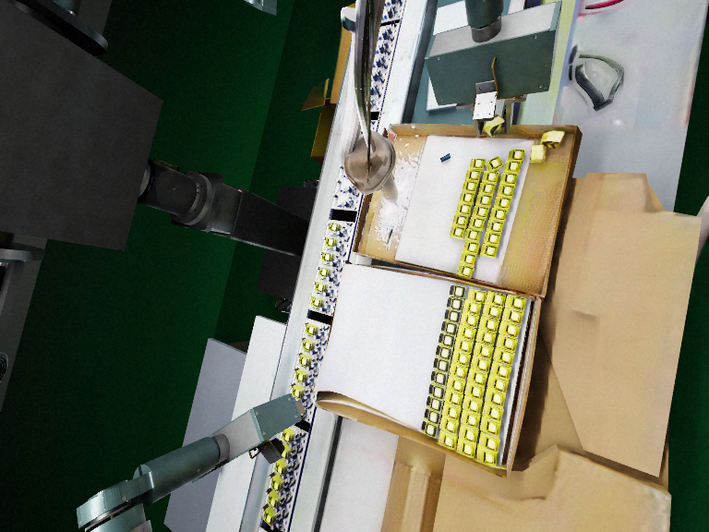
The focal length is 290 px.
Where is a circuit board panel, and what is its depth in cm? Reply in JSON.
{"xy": [282, 515], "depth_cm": 62.6}
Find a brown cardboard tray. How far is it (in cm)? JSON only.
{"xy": [351, 408], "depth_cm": 54.3}
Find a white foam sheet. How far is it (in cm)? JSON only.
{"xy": [438, 191], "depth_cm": 56.7}
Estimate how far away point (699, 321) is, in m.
0.94
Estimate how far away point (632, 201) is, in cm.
44.5
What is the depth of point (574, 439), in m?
0.44
